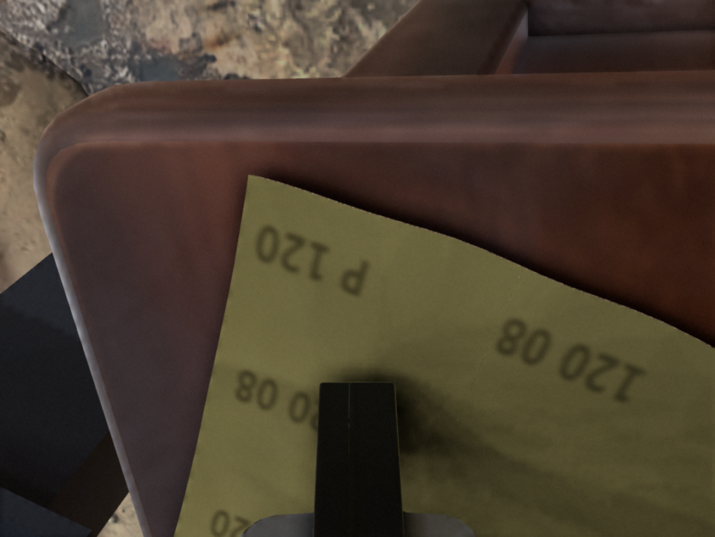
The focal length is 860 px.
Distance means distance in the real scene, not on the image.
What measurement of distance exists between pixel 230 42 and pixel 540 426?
56.3 centimetres

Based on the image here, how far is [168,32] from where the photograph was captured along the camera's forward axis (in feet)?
2.201

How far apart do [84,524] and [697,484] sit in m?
0.443

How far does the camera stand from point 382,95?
0.450 ft

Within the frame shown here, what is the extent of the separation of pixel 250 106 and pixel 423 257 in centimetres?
3.8

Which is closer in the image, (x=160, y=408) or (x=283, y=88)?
(x=283, y=88)

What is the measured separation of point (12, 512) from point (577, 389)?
0.945 feet

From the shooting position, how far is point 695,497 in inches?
5.83

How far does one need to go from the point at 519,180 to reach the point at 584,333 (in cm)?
2.7

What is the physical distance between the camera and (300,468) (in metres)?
0.173

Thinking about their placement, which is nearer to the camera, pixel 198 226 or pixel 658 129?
pixel 658 129

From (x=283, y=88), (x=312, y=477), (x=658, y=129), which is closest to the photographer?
(x=658, y=129)

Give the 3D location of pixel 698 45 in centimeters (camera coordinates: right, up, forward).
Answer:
(11.6, 7.6, 29.0)

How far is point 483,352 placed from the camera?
146 mm

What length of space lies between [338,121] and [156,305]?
5.5 cm

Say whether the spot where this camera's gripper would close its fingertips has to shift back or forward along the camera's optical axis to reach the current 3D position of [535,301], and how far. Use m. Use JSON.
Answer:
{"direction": "back", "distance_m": 0.020}

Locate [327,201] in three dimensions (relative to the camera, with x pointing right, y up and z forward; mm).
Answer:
(-5, 11, 137)

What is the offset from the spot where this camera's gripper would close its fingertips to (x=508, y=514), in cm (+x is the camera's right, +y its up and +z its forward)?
(2.9, -1.7, 0.6)

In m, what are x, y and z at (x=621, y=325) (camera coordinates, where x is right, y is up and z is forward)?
(0.042, -0.009, 0.134)

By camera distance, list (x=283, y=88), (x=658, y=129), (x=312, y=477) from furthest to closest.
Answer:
1. (x=312, y=477)
2. (x=283, y=88)
3. (x=658, y=129)

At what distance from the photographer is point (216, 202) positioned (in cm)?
14.9

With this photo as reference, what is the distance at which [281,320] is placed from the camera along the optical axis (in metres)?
0.155

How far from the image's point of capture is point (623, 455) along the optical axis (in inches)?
5.83

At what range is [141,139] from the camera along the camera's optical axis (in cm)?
14.7

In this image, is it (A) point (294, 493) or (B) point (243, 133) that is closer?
(B) point (243, 133)

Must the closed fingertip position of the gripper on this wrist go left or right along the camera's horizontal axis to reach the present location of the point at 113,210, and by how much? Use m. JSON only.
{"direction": "left", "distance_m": 0.045}

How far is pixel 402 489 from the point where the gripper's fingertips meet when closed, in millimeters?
20
